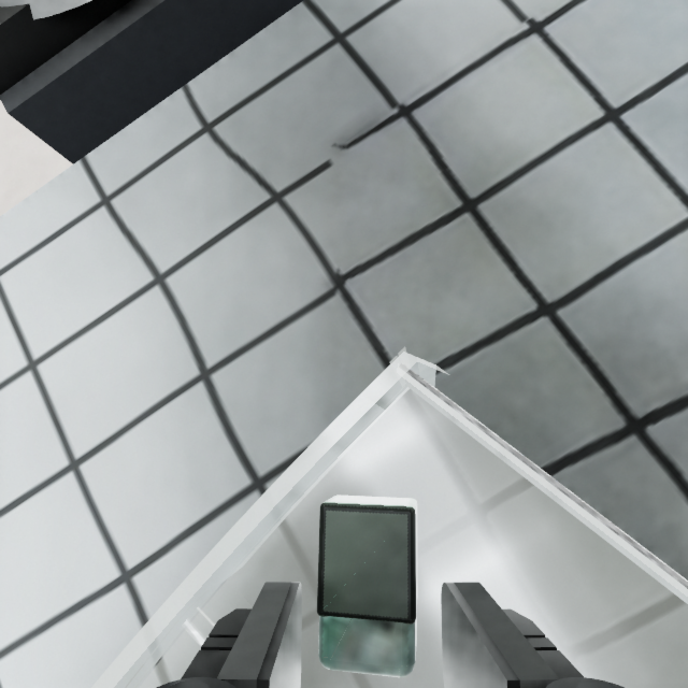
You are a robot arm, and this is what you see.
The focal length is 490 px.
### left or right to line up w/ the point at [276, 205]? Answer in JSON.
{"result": "left"}

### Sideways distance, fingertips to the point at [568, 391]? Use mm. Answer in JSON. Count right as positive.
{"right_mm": 54}

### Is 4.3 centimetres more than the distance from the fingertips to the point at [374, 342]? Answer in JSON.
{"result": false}

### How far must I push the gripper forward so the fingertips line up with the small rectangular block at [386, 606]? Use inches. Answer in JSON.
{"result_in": 0.2}

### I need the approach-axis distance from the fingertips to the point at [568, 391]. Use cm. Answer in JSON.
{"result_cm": 3.5}

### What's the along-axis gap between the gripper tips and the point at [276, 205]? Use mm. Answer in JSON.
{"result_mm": 54}

